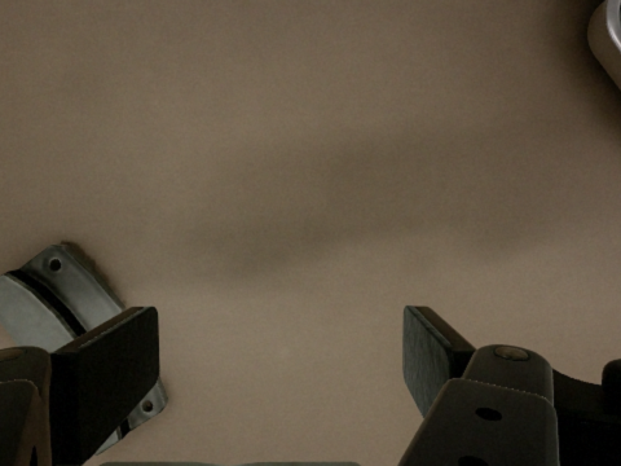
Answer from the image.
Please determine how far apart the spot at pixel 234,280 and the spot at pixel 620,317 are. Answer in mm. 169 mm.
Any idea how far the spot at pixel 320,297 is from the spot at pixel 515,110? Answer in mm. 115 mm.
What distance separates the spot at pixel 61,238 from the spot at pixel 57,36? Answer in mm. 88 mm.
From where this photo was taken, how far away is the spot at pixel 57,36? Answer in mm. 170 mm.
